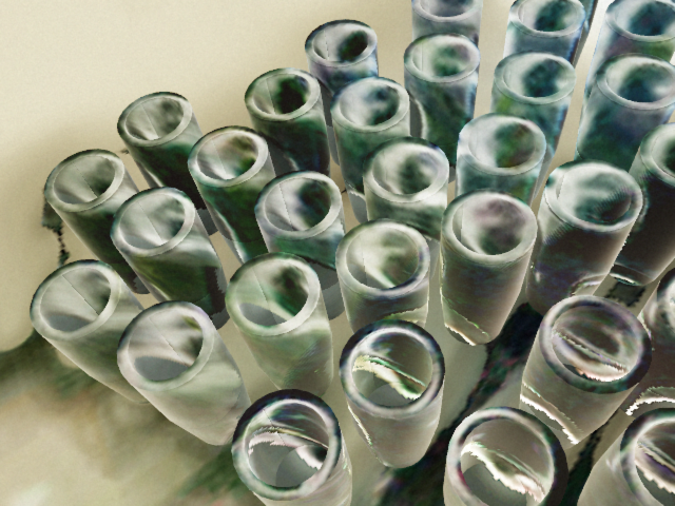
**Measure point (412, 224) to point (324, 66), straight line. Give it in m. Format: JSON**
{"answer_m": 0.062}

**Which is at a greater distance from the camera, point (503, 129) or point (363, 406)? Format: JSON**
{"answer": "point (503, 129)"}

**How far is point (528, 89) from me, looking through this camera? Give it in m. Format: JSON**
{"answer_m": 0.199}

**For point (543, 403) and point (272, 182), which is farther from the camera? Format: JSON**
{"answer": "point (272, 182)"}

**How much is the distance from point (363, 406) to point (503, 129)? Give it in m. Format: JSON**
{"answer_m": 0.092}

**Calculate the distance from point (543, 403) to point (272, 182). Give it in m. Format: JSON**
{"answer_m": 0.090}

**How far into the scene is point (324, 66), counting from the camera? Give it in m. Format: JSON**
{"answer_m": 0.197}

